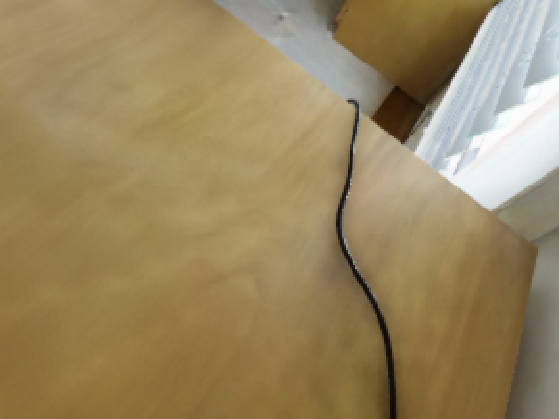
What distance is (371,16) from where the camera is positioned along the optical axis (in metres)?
1.54

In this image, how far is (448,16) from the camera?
1407mm

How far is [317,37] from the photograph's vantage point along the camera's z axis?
164.8 centimetres

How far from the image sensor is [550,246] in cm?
38.6
